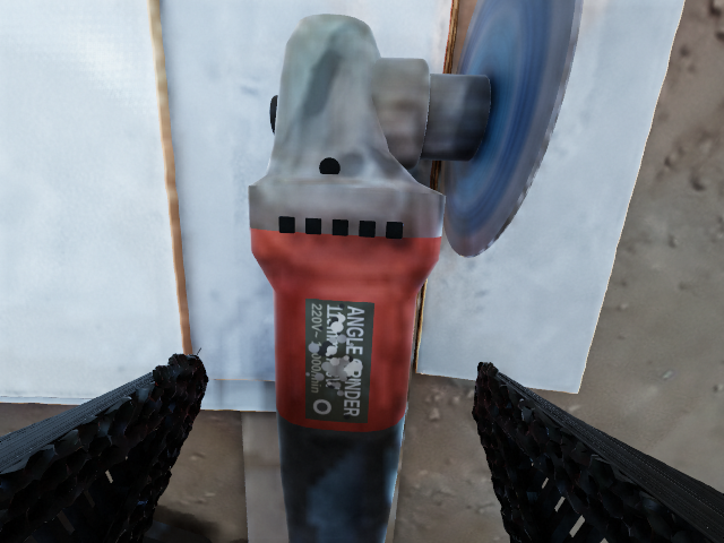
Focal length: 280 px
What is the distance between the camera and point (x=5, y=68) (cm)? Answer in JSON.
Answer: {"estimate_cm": 12.2}
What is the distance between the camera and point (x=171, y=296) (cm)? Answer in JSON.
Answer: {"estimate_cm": 15.0}
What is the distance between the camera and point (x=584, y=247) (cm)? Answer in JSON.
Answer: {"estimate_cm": 16.3}
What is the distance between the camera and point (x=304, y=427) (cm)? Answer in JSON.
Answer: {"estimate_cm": 10.8}
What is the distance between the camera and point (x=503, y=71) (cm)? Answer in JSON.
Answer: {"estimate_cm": 8.4}
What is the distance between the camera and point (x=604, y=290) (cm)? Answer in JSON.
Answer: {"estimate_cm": 16.8}
